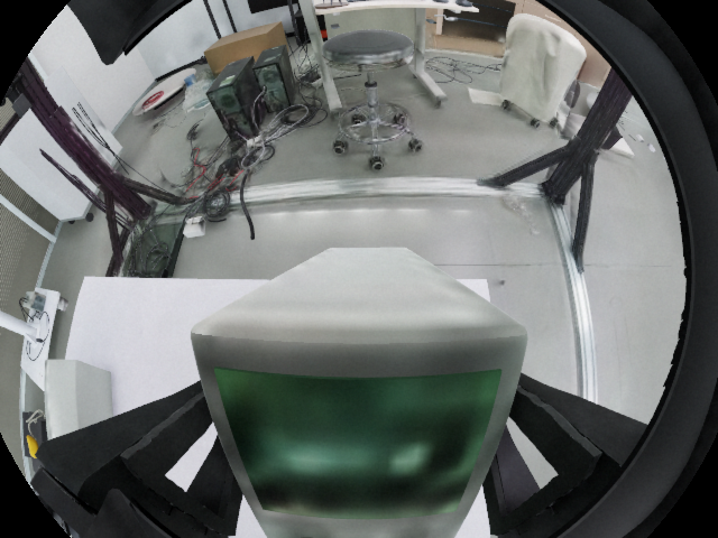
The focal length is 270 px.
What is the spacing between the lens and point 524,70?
40.52 inches

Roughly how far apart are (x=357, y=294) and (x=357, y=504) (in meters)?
0.069

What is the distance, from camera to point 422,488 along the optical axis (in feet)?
0.194

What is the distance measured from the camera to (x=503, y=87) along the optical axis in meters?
1.284

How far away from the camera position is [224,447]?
6.0cm

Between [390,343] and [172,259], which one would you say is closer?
[390,343]

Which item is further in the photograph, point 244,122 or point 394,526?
point 244,122

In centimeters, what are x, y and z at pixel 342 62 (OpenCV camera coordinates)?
(-5.6, -70.8, 74.1)

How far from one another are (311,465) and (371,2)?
1.500 meters

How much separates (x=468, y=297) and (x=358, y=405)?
4.7 cm

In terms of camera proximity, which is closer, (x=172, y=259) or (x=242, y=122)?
(x=172, y=259)

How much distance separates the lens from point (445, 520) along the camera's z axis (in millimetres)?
64

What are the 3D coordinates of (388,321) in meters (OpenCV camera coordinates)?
(0.007, 0.012, 0.062)

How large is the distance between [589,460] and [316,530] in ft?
0.303

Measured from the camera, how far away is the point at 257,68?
3.815 ft

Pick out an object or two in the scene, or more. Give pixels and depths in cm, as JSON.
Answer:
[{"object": "computer", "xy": [241, 85], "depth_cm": 112.7}, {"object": "grey-green box", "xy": [341, 399], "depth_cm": 5.4}, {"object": "chair", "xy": [526, 80], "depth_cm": 107.6}, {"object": "stool", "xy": [370, 45], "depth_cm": 72.7}]

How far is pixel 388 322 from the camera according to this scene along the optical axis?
0.200 feet

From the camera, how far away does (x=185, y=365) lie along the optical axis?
0.307m
